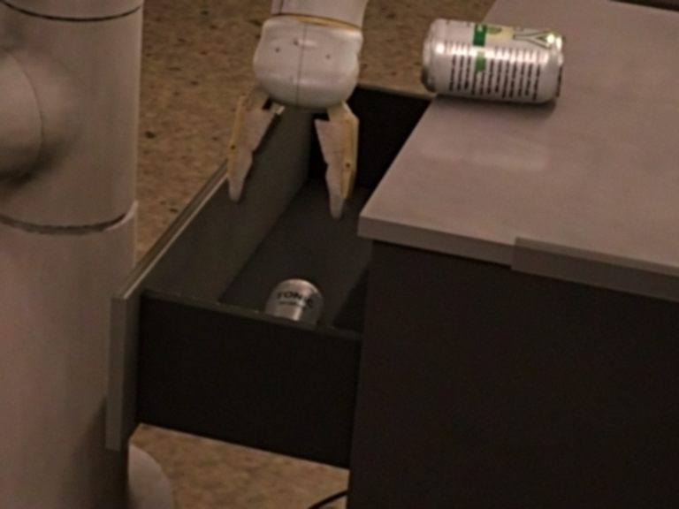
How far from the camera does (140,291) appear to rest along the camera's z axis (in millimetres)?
1568

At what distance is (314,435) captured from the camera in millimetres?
1580

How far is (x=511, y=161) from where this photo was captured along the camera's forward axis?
1.56m

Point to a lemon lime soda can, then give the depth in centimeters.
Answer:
(453,54), 164.0 centimeters

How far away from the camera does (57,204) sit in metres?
1.82

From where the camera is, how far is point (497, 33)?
164.8cm

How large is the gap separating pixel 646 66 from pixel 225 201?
0.41 meters

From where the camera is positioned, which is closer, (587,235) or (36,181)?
(587,235)

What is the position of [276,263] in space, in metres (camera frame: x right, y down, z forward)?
(-0.063, 0.009, 1.886)

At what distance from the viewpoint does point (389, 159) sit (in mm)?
2038

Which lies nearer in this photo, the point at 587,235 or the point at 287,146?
the point at 587,235

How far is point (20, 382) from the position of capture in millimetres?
1904

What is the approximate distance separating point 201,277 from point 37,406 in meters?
0.28

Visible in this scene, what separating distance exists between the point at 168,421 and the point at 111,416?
5.2 cm

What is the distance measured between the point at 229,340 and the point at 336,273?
13.02 inches

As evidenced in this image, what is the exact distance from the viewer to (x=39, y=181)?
5.933ft

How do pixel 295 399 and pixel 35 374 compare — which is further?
pixel 35 374

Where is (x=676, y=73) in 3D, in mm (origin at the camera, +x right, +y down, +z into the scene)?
(313, -168, 1769)
